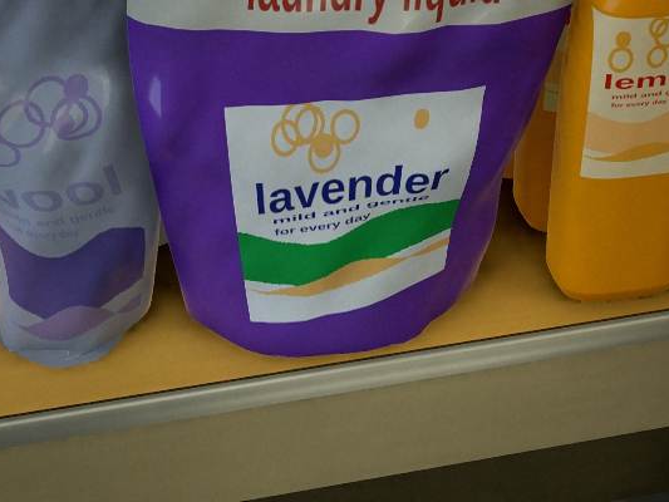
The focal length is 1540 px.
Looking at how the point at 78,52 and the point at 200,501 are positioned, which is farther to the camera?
the point at 200,501

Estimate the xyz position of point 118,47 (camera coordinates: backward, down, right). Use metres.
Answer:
(-0.640, -0.085, -0.090)

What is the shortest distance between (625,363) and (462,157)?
14.0cm

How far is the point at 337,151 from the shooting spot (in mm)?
655

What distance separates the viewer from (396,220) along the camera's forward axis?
685mm

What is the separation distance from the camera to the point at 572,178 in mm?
692

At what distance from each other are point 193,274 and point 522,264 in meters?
0.169

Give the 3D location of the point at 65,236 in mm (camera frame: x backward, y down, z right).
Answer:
(-660, -6, -115)

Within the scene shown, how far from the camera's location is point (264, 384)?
2.295 ft

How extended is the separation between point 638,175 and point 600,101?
0.151ft

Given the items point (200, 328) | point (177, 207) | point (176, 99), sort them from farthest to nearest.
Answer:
point (200, 328) → point (177, 207) → point (176, 99)

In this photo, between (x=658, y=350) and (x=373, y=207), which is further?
(x=658, y=350)

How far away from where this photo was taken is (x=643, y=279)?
28.71 inches

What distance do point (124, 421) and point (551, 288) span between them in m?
0.217

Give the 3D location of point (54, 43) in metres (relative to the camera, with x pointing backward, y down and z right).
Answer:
(-0.629, -0.085, -0.115)

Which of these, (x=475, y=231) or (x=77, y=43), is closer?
(x=77, y=43)

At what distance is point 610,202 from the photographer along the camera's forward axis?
0.695 m

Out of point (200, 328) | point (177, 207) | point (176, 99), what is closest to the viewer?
point (176, 99)

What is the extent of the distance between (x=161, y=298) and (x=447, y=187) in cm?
15.8

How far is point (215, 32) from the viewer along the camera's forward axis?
617 millimetres

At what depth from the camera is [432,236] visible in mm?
698

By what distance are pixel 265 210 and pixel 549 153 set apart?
159mm

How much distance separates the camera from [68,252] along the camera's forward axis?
66.6 centimetres
